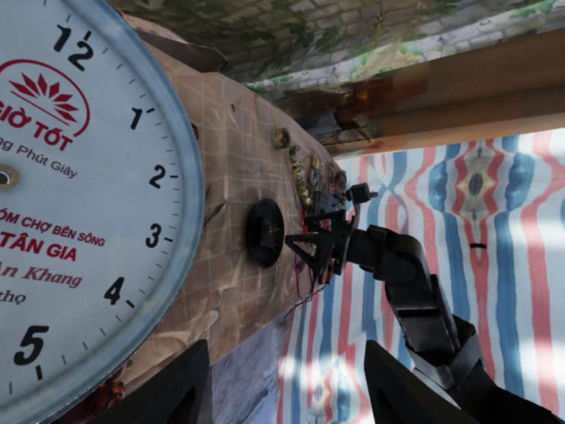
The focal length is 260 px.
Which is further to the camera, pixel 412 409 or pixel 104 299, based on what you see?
pixel 104 299

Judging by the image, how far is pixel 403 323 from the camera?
412 millimetres

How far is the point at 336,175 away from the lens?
0.821 m

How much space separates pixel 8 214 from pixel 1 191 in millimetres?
13

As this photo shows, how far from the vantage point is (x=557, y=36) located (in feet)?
1.755

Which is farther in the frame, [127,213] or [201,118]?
[201,118]

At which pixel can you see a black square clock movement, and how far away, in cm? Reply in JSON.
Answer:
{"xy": [266, 241], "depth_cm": 46.8}

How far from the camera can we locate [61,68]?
176 millimetres

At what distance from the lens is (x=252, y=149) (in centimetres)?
45.4

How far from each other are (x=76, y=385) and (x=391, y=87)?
885mm

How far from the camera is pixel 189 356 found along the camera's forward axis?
8.5 centimetres

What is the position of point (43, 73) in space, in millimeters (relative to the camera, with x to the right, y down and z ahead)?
(-152, -88, 167)

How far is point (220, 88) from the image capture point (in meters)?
0.384

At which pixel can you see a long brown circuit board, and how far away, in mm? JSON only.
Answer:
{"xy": [296, 175], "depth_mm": 594}

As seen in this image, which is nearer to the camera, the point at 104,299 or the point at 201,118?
the point at 104,299

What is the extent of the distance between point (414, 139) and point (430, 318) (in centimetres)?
90.7

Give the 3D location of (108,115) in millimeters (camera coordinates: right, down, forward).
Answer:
(-134, -74, 201)

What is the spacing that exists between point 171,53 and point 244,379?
1.336 metres

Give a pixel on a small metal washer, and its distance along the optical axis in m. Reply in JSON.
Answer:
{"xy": [12, 171], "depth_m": 0.152}

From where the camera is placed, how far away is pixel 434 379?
45.7cm
